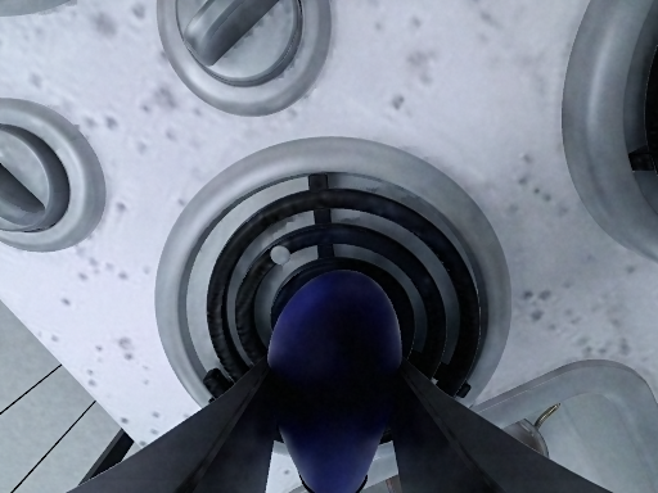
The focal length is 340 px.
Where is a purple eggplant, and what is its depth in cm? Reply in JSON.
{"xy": [336, 441], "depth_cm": 8.6}
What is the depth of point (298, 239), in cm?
10.9
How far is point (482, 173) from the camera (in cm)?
12.0
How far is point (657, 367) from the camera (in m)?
0.140
